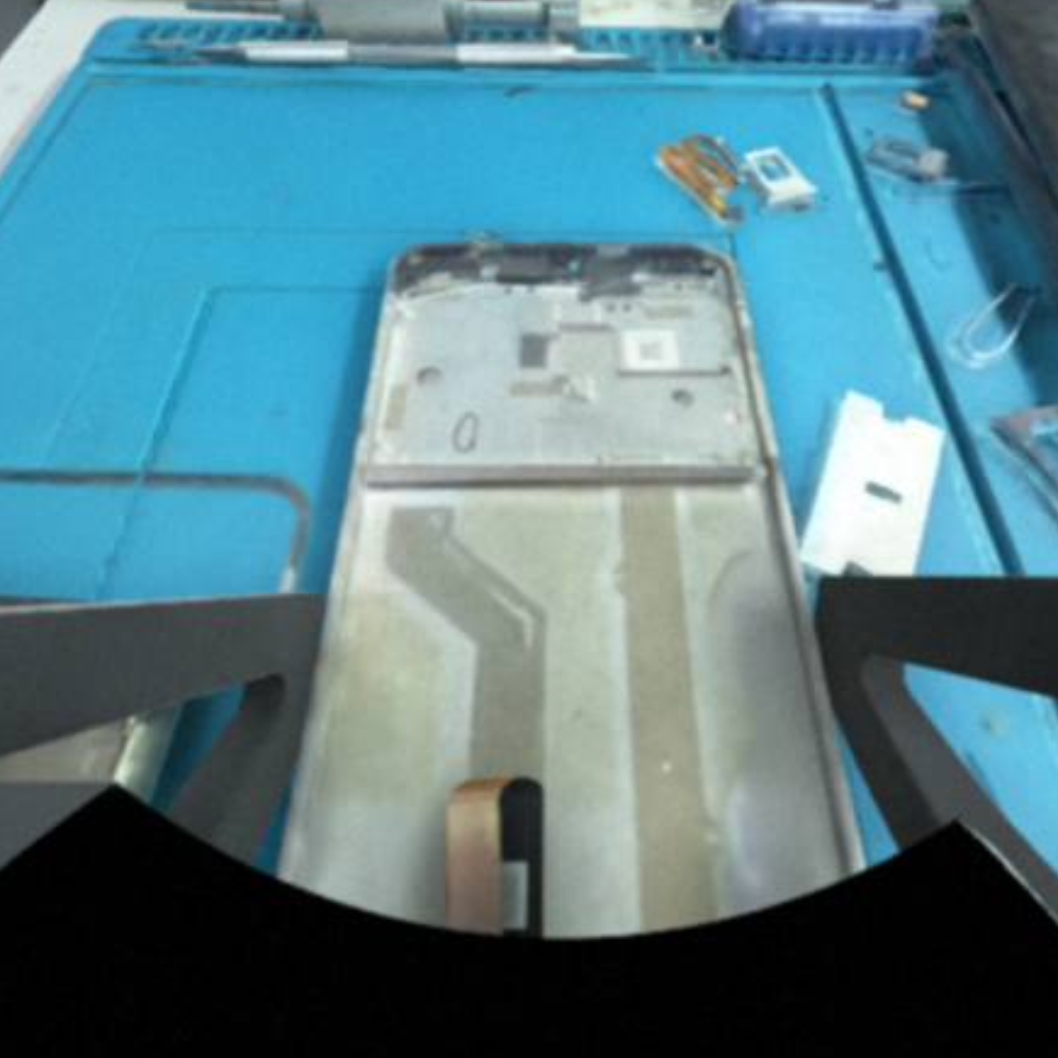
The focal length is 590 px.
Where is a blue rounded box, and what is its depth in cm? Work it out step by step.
Pixel: (867, 18)
Edges: (693, 7), (936, 22)
Size in the image = sqrt((936 - 693)^2 + (22 - 7)^2) = 243 px
Actual size: about 7.0 cm
Depth = focal length * actual size / size in the image = 590 * 7.0 / 243 = 17.0 cm
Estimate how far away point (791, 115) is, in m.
0.172
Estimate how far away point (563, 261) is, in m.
0.131
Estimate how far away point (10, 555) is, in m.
0.104
